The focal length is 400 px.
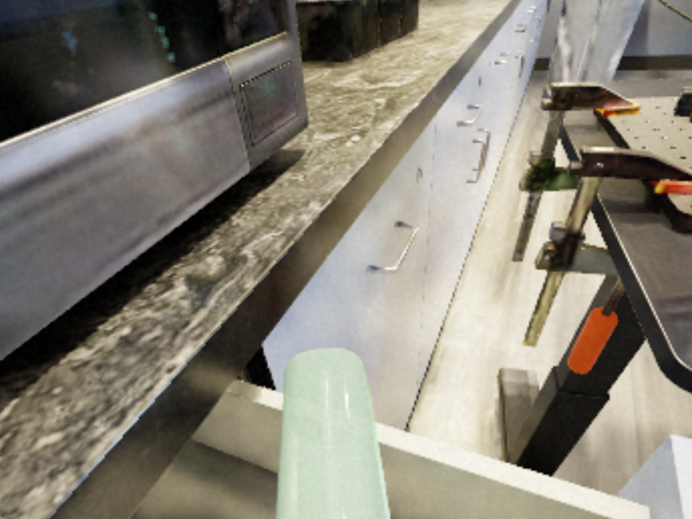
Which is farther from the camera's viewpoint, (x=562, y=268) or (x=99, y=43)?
(x=562, y=268)

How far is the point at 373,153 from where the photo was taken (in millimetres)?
371

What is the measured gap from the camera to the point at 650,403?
104.8 centimetres

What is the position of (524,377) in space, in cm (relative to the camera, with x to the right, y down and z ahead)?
(45.8, 32.3, 101.2)

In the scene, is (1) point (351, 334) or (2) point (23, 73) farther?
(1) point (351, 334)

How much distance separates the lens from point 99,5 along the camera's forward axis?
0.645 feet

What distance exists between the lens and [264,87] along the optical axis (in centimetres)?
31.1

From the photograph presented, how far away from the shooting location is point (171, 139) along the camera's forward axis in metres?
0.235

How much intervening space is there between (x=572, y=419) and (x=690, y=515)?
1.998 feet

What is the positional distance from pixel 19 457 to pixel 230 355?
97mm

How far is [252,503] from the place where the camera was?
269 millimetres

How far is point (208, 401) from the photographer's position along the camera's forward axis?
190mm

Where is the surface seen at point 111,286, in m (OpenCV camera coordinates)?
(-0.139, 0.020, 0.228)

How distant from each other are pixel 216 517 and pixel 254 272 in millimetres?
193

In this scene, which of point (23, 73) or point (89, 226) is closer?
point (23, 73)

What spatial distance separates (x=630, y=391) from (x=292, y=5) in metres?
1.249

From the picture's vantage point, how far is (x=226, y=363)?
7.94 inches
